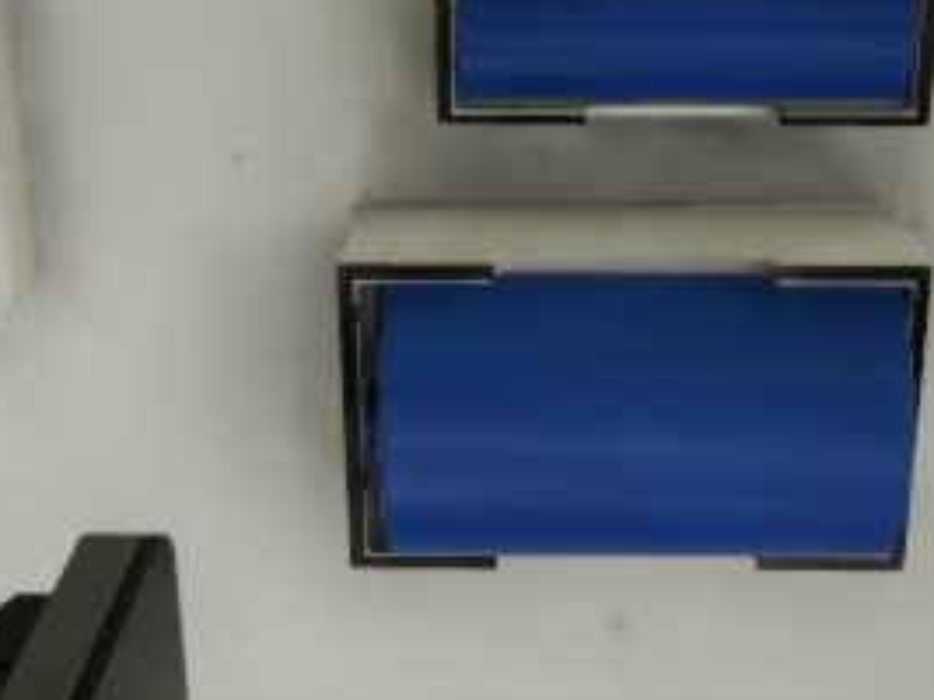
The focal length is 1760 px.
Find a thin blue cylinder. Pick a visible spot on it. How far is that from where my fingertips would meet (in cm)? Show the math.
Where the fingertips would meet: at (587, 622), depth ~ 15.2 cm
Thin blue cylinder: at (624, 50), depth ~ 19.0 cm
Forward = object depth - fingertip depth = 19.0 - 15.2 = 3.8 cm
Right of the fingertips ~ 0.5 cm
Down from the fingertips ~ -5.6 cm
Total distance = sqrt(forward**2 + right**2 + down**2) = sqrt(3.8**2 + 0.5**2 + (-5.6)**2) = 6.8 cm
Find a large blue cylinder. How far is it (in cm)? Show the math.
Location: (592, 393)
Edges: (363, 414), (913, 414)
Size in the image = 913 - 363 = 550 px
Real size ~ 5.9 cm
Distance = focal length * real size / size in the image = 1760 * 5.9 / 550 = 18.9 cm
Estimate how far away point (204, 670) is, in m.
0.239
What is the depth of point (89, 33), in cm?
20.5
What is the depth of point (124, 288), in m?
0.217
